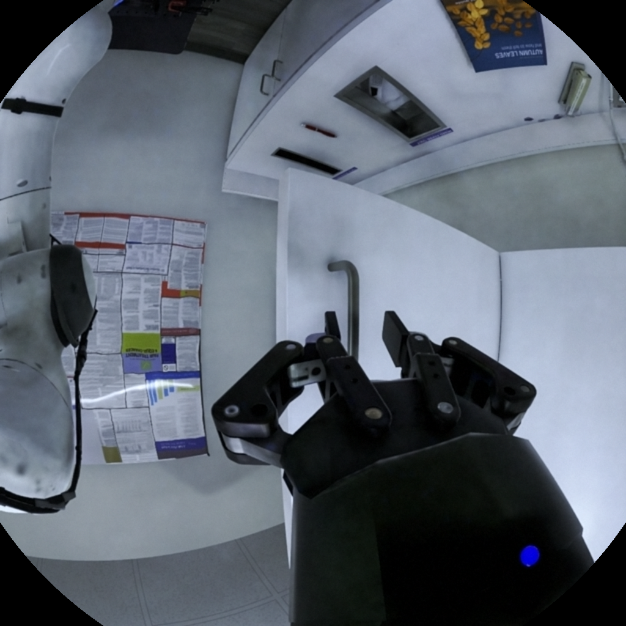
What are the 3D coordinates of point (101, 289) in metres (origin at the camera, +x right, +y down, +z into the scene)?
(-0.762, -0.085, 0.714)

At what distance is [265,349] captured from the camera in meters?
1.121

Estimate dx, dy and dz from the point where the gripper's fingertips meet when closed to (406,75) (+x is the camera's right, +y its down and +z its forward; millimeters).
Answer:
(203, -603, 251)

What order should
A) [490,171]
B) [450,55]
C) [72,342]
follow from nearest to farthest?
[72,342] < [450,55] < [490,171]

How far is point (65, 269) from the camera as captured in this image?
174 mm

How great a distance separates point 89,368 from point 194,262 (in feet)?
1.919

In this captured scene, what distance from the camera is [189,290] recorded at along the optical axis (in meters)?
0.915

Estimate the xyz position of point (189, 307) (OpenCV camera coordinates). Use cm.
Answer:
(-47.4, -2.2, 91.7)

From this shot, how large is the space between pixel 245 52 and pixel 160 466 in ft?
7.054

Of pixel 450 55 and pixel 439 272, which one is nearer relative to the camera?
pixel 439 272

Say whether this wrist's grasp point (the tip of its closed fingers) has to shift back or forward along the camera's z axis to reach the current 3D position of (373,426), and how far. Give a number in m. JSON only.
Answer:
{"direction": "back", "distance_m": 0.104}

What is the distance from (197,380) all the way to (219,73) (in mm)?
1507

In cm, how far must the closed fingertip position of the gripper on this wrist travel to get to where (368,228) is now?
9.2

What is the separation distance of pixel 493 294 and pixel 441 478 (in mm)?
459

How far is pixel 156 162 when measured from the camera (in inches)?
31.17

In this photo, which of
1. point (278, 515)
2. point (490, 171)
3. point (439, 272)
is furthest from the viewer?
point (278, 515)

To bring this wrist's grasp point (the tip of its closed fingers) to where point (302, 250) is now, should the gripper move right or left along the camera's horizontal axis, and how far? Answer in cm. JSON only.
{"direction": "left", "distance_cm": 3.9}

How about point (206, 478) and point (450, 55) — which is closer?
point (450, 55)

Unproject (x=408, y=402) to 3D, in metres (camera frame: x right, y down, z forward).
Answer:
(0.035, 0.033, 0.088)

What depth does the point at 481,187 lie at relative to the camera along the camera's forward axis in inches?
26.41

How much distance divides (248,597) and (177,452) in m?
0.784

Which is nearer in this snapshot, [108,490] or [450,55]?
[450,55]

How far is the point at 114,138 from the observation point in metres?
0.664

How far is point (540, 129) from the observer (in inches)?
16.89

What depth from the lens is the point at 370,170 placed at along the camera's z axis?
0.989 m

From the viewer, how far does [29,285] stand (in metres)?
0.142

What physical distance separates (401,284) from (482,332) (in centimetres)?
22.7
